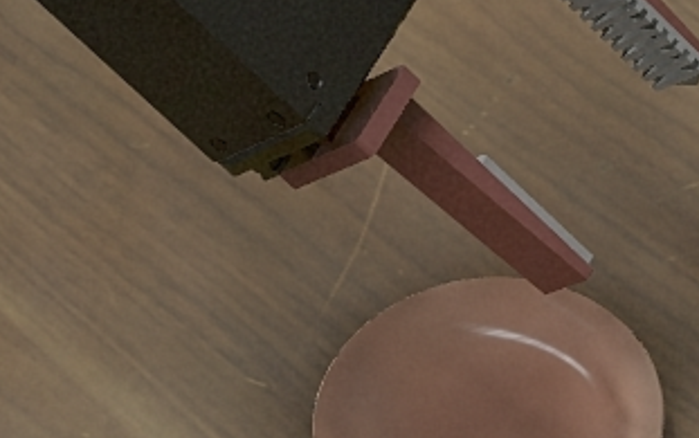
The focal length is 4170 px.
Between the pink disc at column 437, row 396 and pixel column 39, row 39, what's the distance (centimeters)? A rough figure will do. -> Approx. 19 cm
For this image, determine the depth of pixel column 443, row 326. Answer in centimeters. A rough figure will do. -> Approx. 119 cm
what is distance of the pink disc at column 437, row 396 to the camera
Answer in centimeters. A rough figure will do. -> Approx. 118 cm
